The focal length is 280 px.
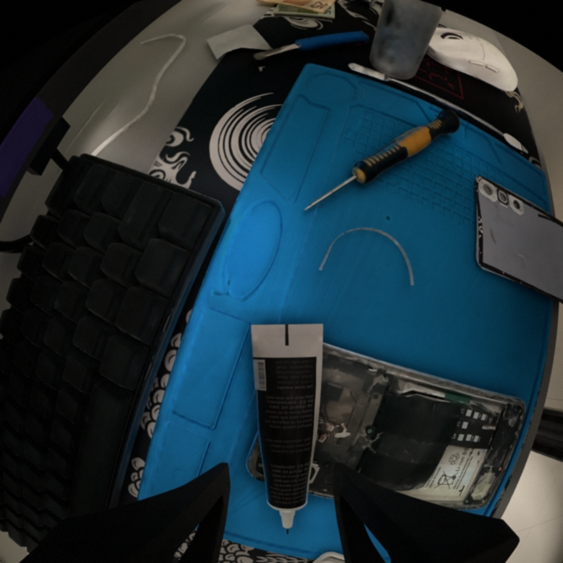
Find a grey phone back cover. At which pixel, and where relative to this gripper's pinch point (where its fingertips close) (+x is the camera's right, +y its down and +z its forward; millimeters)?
(527, 237), offset (177, -111, 50)

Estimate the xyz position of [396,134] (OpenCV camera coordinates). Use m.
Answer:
(0.078, -0.099, 0.159)

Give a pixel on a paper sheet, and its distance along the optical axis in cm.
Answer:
[236,38], 17.9 cm

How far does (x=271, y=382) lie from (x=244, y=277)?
5.5cm

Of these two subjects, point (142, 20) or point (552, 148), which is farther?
point (552, 148)

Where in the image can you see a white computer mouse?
(493,73)

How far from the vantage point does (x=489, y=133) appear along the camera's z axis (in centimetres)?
16.6

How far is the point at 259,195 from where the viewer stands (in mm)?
147

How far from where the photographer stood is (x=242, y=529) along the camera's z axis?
112 mm

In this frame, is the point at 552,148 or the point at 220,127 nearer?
the point at 220,127

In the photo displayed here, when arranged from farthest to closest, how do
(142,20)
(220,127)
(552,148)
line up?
(552,148) → (220,127) → (142,20)

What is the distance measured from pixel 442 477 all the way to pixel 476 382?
5.9 centimetres

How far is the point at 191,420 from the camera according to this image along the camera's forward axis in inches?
4.92

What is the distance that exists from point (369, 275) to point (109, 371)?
0.135m

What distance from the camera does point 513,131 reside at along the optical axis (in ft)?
0.557

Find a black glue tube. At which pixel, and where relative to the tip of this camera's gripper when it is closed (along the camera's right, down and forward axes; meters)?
(283, 414), offset (0.001, -0.025, 0.011)

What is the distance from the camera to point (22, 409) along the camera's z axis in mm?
96

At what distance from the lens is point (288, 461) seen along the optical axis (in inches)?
3.88

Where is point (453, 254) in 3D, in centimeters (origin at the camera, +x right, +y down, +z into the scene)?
(10.2, -1.6, 14.3)

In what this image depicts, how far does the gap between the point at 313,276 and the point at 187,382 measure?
3.31 inches

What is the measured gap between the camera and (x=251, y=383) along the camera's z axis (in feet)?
0.420
